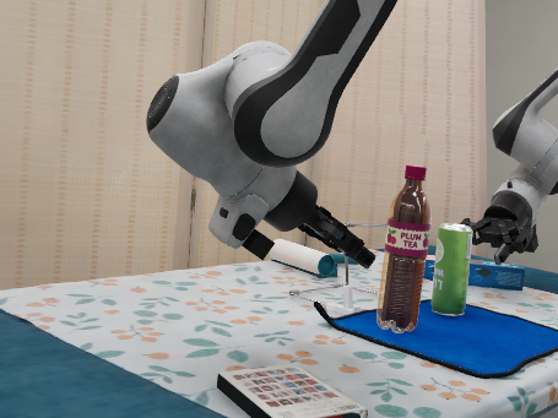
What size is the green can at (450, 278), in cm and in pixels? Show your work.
Real size ≈ 15.3 cm
Edge pixels: (447, 316), (456, 223)
Apparent size = √((456 − 447)² + (316 − 223)²) = 93 px
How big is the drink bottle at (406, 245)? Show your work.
Real size ≈ 22.1 cm
Edge pixels: (396, 333), (414, 180)
Apparent size = √((414 − 396)² + (333 − 180)²) = 154 px
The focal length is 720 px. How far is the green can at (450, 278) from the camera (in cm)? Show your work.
Depth = focal length × real size ÷ apparent size = 720 × 15.3 ÷ 93 = 118.5 cm
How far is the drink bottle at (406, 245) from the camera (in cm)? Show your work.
Depth = focal length × real size ÷ apparent size = 720 × 22.1 ÷ 154 = 103.3 cm
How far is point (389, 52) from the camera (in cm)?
191.7
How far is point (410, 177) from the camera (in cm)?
103.1
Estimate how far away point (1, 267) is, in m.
1.349
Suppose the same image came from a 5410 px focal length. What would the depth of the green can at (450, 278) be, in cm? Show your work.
Depth = focal length × real size ÷ apparent size = 5410 × 15.3 ÷ 93 = 890.0 cm
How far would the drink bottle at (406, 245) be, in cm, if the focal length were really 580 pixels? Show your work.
Depth = focal length × real size ÷ apparent size = 580 × 22.1 ÷ 154 = 83.2 cm
